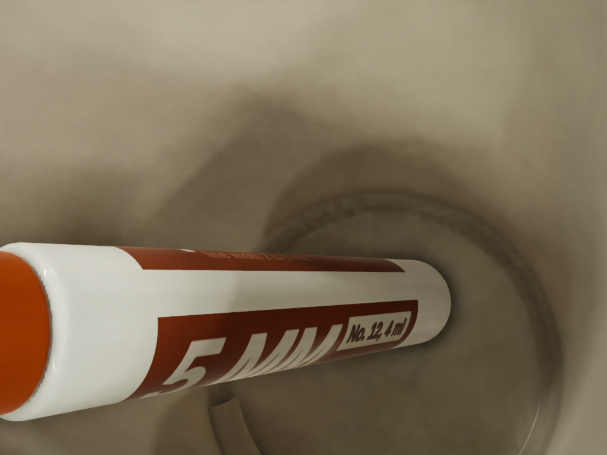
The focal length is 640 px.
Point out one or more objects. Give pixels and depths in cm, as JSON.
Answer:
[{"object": "marker", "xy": [221, 323], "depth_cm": 7.2}]

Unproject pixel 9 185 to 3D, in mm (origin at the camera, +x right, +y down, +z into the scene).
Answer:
(-38, -5, 83)

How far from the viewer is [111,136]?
9.5 centimetres

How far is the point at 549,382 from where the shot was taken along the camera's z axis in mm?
125

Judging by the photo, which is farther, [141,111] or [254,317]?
[141,111]

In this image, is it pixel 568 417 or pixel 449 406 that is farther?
pixel 449 406

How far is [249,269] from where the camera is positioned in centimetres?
8.0

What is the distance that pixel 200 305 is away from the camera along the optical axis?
69 millimetres

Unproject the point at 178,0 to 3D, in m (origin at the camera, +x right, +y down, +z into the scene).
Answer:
(-0.017, -0.030, 0.085)

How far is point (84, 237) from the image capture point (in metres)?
0.098

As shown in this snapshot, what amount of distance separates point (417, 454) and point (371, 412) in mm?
12

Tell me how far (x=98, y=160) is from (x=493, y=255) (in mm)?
85

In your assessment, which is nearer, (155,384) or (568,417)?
(155,384)

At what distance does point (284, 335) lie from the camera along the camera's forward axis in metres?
0.082

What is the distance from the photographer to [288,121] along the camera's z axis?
11.6cm

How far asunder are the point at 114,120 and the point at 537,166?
64 millimetres

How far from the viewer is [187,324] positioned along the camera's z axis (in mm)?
67
